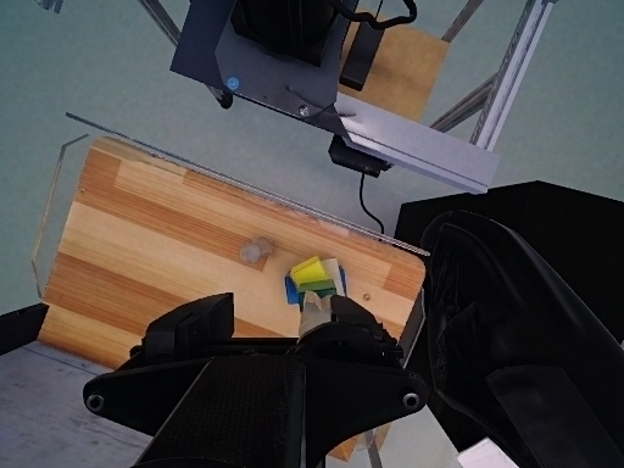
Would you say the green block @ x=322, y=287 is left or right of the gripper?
Right
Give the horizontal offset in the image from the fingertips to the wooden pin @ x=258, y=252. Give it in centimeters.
Left by 3.1 cm
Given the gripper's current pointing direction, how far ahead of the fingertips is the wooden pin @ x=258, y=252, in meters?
0.092 m
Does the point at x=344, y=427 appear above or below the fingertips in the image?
Below
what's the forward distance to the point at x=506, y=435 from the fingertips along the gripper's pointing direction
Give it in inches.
6.8 in
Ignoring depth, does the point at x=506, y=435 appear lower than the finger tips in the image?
Yes
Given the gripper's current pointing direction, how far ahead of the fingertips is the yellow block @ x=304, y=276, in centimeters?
8.1 cm
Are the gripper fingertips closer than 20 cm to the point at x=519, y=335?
No
